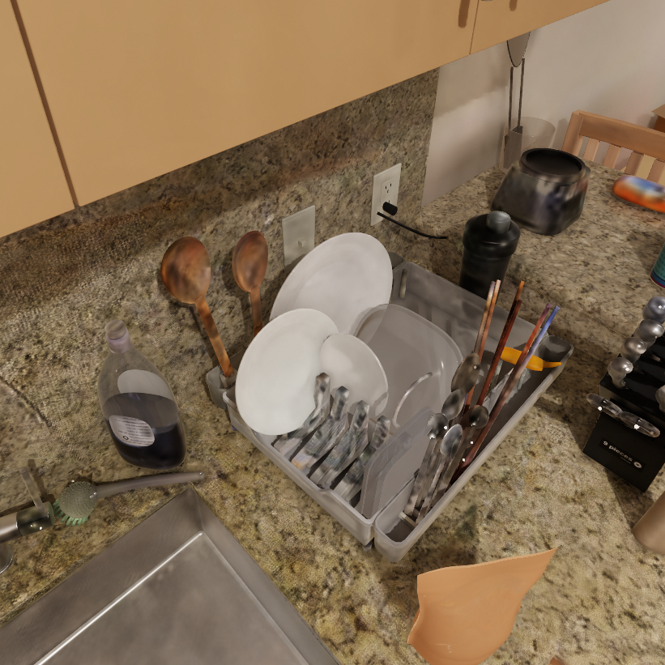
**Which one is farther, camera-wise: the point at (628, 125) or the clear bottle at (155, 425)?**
The point at (628, 125).

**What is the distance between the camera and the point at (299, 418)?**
About 0.873m.

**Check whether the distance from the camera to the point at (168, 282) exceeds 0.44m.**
Yes.

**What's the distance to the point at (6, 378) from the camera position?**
About 0.690m.

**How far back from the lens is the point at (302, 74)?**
About 0.387m.

